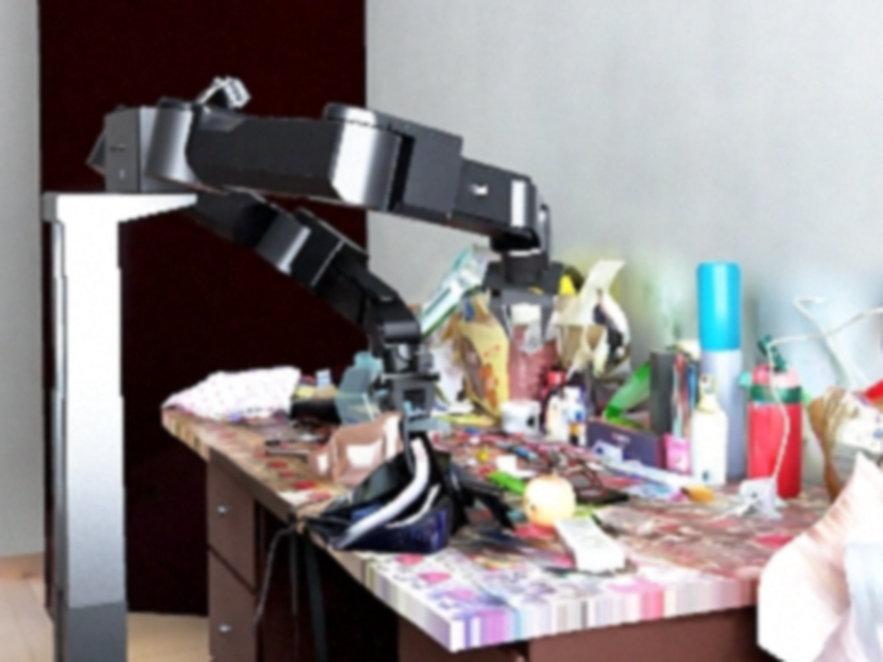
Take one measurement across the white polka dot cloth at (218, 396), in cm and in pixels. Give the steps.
Physical size ≈ 23.1 cm
Opposite edges: (167, 400), (294, 391)
Size in pixels = √((294 − 167)² + (400 − 391)²) = 127 px
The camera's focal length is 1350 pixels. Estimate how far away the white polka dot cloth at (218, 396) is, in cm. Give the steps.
Distance = focal length × physical size / size in pixels = 1350 × 23.1 / 127 = 245.6 cm
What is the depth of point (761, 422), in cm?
183.7
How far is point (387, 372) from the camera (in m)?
2.125
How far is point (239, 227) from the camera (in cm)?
226.9
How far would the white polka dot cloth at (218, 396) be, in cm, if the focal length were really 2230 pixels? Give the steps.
Distance = focal length × physical size / size in pixels = 2230 × 23.1 / 127 = 405.6 cm
